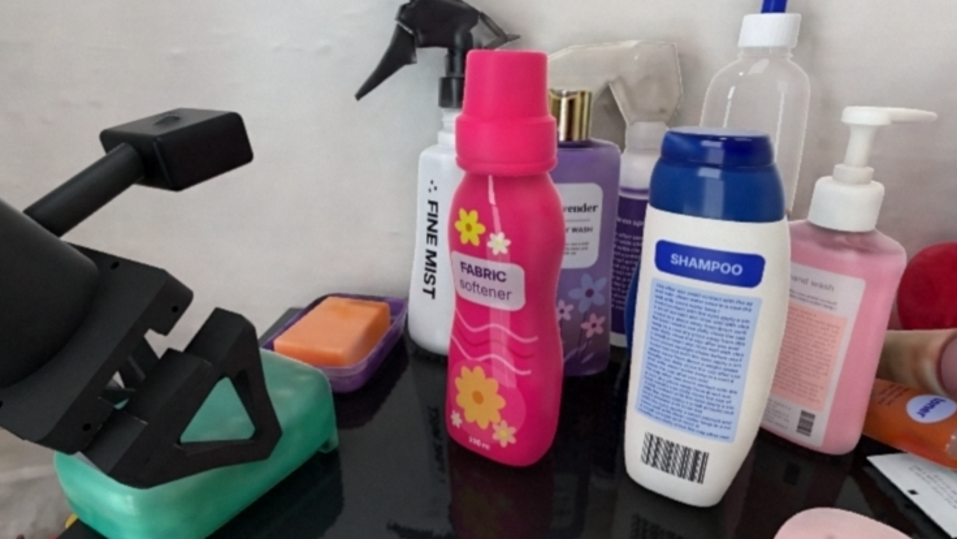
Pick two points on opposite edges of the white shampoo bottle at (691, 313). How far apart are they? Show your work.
Physical size ≈ 6.3 cm
Opposite edges: (636, 308), (785, 323)
Size in the image = sqrt((785 - 636)^2 + (323 - 308)^2) = 150 px
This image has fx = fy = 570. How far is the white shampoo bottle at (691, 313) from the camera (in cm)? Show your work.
Depth = focal length * physical size / size in the image = 570 * 6.3 / 150 = 23.9 cm
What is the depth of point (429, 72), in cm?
41.3
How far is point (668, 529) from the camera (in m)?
0.272
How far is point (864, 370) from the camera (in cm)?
29.9
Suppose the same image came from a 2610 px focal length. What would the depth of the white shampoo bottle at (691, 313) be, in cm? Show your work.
Depth = focal length * physical size / size in the image = 2610 * 6.3 / 150 = 109.6 cm
